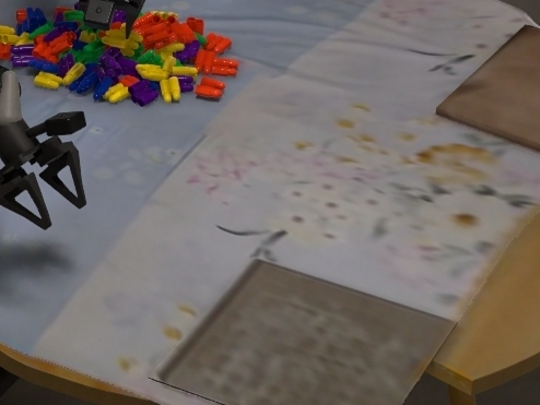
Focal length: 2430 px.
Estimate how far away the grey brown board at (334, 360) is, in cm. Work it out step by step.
True span ~ 30.8 cm
Opposite edges: (200, 318), (414, 386)
Span in the image = sqrt((414 - 200)**2 + (386 - 318)**2) = 225 px
Depth = focal length * true span / span in the image = 2430 * 30.8 / 225 = 332.6 cm
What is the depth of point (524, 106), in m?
3.737
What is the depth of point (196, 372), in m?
3.207
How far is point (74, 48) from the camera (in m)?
3.853
